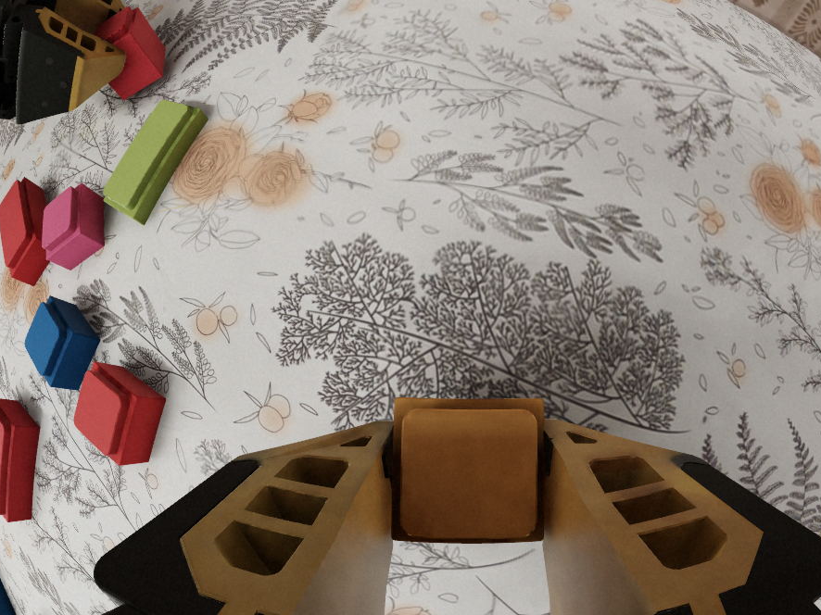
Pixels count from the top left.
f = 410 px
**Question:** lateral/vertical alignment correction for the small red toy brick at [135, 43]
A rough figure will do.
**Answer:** Left 18cm and up 13cm.

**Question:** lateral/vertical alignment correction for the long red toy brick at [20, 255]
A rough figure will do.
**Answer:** Left 24cm and up 3cm.

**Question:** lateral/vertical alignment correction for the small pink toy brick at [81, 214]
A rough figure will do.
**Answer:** Left 19cm and up 4cm.

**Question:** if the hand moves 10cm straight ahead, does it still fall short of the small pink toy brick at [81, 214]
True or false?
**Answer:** False.

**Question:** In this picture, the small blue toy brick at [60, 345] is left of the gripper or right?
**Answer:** Left.

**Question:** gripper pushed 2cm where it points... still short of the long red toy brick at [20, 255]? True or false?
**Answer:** True.

